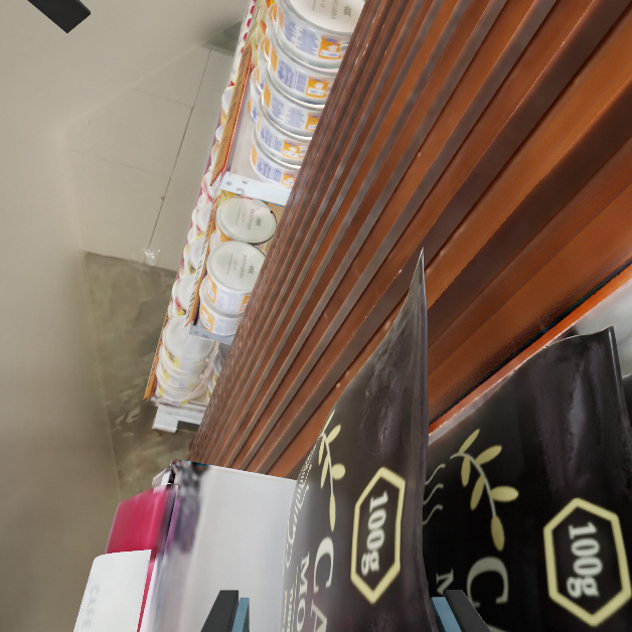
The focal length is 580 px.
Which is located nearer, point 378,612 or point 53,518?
point 378,612

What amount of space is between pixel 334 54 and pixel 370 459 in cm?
65.1

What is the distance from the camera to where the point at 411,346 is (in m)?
0.128

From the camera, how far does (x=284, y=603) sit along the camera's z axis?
16.2cm

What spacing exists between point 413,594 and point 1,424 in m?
1.554

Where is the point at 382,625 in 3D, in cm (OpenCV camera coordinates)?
(1.2, 5.4, 10.0)

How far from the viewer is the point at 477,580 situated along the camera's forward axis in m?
0.142

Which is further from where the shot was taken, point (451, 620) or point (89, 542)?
point (89, 542)

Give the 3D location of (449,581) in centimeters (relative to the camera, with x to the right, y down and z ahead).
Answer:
(3.5, 7.0, 15.1)

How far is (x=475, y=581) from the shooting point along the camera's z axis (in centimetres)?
14.2

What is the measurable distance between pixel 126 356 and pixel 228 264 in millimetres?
709

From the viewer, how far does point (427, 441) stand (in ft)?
0.334

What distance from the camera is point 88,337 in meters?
1.606

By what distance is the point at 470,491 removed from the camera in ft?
0.509

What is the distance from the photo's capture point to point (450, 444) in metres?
0.175

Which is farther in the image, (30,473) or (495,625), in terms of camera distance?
(30,473)

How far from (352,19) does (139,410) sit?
3.815 ft

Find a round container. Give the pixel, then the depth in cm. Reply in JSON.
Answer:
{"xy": [261, 158], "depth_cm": 81.4}
